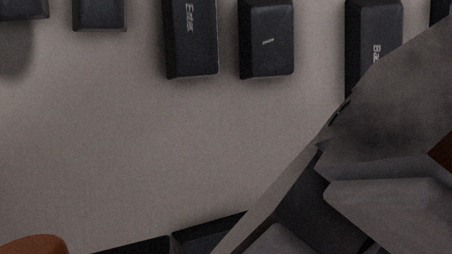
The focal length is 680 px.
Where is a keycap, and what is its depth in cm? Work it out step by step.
Position in the image: (189, 35)
Edge pixels: (162, 16), (216, 12)
Size in the image = √((216 − 162)² + (16 − 12)²) = 54 px
True size ≈ 1.8 cm
Depth = focal length × true size ÷ size in the image = 680 × 1.8 ÷ 54 = 22.7 cm
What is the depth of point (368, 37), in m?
0.22
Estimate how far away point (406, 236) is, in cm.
6.6
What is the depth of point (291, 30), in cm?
22.0
